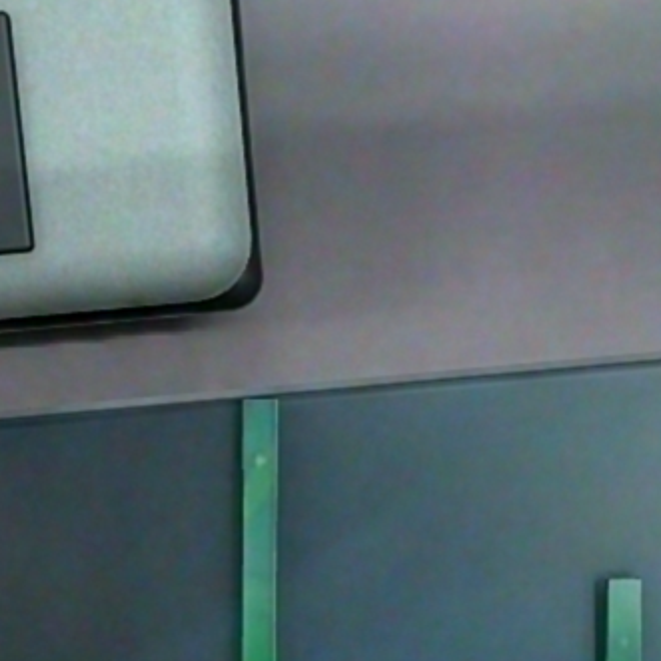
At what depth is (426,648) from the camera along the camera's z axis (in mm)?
168

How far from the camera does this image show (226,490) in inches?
6.54

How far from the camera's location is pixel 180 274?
718 millimetres

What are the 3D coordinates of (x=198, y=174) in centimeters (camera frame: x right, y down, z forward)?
(-8.5, -9.8, 71.3)

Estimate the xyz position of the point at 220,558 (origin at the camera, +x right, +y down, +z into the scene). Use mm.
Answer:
(-17, 35, 166)

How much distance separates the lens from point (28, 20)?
706mm

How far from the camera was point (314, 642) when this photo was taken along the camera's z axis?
0.546ft

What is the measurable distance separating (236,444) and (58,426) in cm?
2.7

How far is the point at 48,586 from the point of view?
0.164 meters

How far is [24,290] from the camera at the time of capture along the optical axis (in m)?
0.713

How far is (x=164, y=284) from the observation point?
0.722m

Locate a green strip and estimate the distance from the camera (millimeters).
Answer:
[262,458], 164 millimeters
